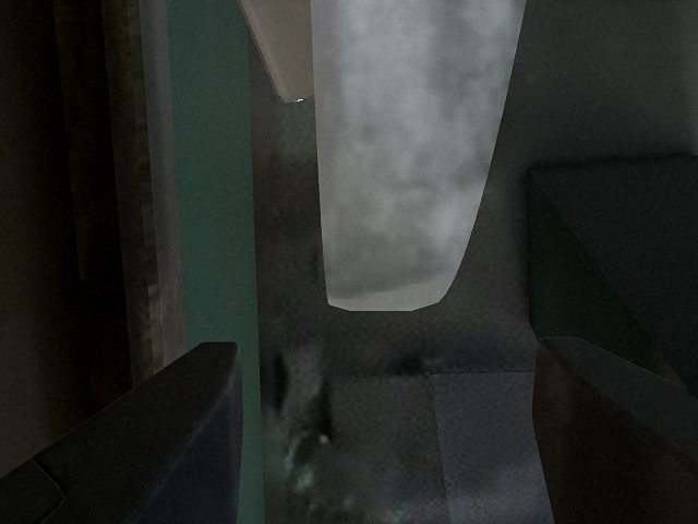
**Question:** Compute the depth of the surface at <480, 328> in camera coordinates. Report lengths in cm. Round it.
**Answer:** 88

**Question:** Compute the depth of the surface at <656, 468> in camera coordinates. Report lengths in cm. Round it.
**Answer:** 8

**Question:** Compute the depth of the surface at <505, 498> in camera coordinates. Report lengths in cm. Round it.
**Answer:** 93

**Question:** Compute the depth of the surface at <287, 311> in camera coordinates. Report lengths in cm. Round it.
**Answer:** 87

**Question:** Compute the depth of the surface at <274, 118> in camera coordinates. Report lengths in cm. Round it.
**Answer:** 82

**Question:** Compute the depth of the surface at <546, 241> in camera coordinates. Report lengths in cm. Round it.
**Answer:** 76

